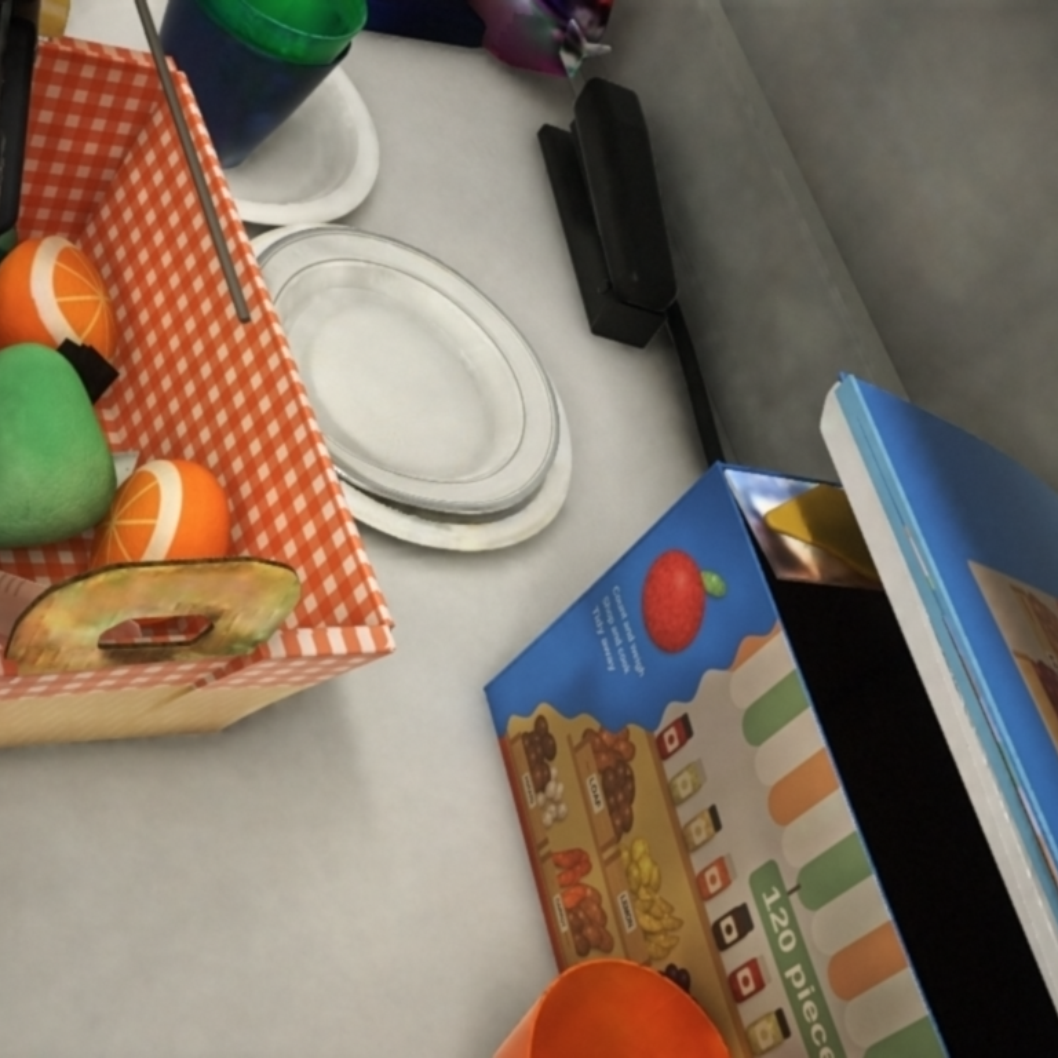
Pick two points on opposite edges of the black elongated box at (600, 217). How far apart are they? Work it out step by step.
True size ≈ 5.6 cm
Edge pixels: (562, 228), (662, 200)
Size in the image = √((662 − 562)² + (228 − 200)²) = 104 px
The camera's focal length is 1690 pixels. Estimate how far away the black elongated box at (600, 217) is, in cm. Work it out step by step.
Distance = focal length × true size ÷ size in the image = 1690 × 5.6 ÷ 104 = 91.0 cm
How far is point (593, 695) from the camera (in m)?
0.619
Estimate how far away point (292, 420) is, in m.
0.573
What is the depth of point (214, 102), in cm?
73.2
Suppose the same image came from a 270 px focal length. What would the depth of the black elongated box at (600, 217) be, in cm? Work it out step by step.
Distance = focal length × true size ÷ size in the image = 270 × 5.6 ÷ 104 = 14.5 cm
